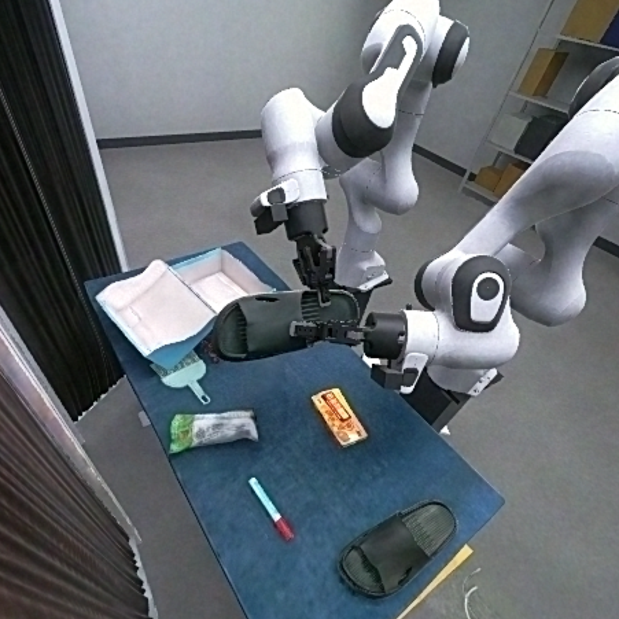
Distance, the yellow food box seen at (x=330, y=406) to the light green hand brush seen at (x=168, y=379)? 16.4 inches
Can you tell how far the teal shoe box seen at (x=176, y=295) is from the camera? 39.0 inches
From this vantage point, how far off is the yellow food box seen at (x=330, y=406)? 34.0 inches
What is the depth value of the light green hand brush seen at (x=168, y=379)? 33.4 inches
